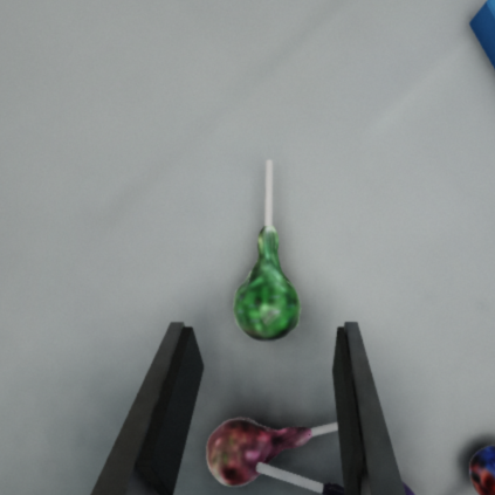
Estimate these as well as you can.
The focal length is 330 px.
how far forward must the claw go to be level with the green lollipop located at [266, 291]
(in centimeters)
~2.6 cm.
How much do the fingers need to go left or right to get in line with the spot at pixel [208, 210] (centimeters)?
Left by 3.0 cm.
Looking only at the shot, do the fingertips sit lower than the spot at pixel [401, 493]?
No.
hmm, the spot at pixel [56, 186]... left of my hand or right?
Left.
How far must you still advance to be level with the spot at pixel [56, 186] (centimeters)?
~7.2 cm.
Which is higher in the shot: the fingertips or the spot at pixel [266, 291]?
The spot at pixel [266, 291].
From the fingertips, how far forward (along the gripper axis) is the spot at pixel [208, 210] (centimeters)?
~6.6 cm.
